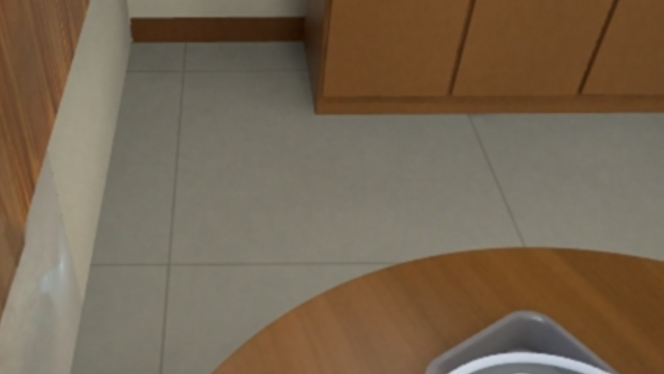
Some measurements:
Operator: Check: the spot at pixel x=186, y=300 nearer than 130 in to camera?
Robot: Yes
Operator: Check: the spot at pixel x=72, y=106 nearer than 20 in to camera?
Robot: No
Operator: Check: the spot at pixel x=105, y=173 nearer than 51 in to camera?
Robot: No
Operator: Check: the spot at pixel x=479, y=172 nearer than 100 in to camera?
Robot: Yes
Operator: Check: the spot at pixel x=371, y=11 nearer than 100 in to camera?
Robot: Yes
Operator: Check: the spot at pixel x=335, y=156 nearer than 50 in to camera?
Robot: No
